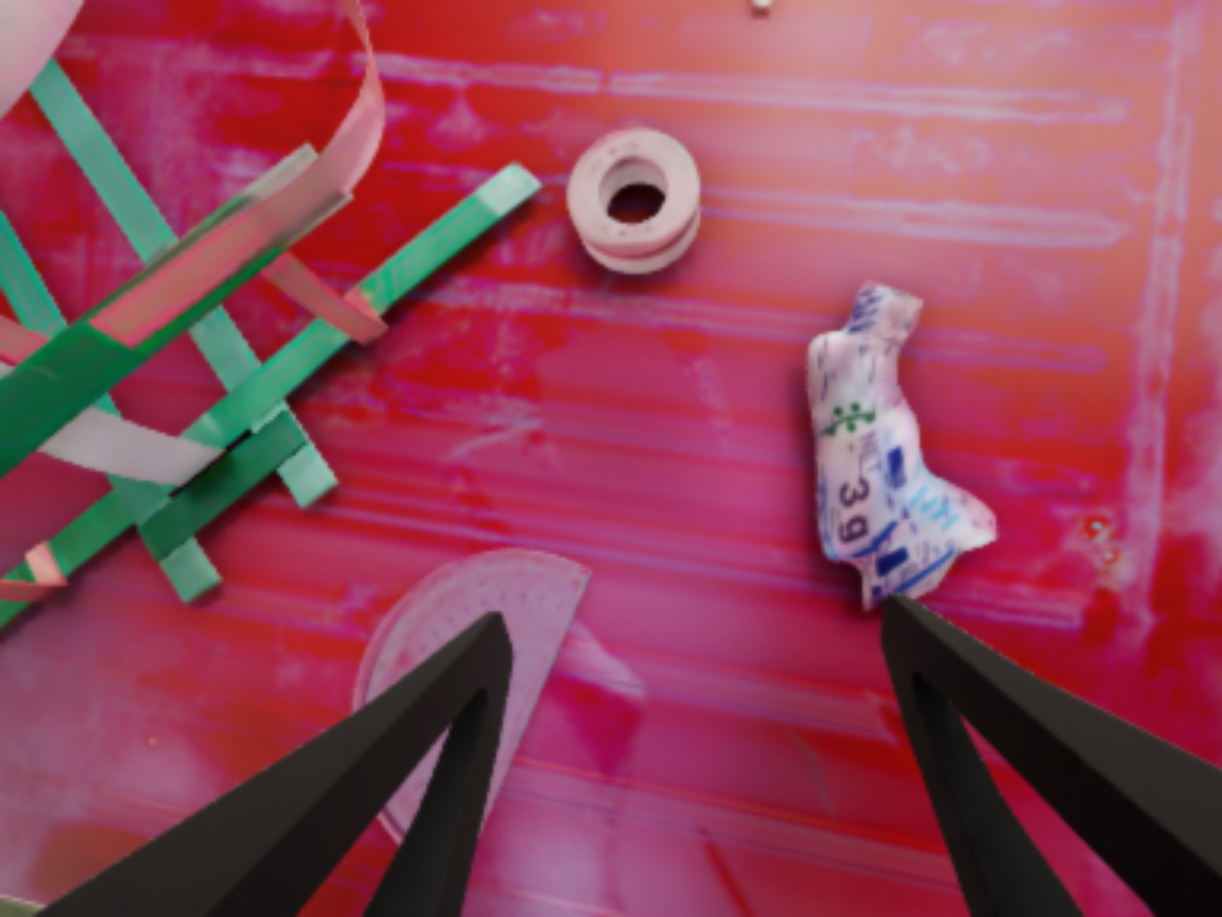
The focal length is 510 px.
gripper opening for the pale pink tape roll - 42 millimetres.
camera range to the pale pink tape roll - 158 millimetres.
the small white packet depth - 145 millimetres.
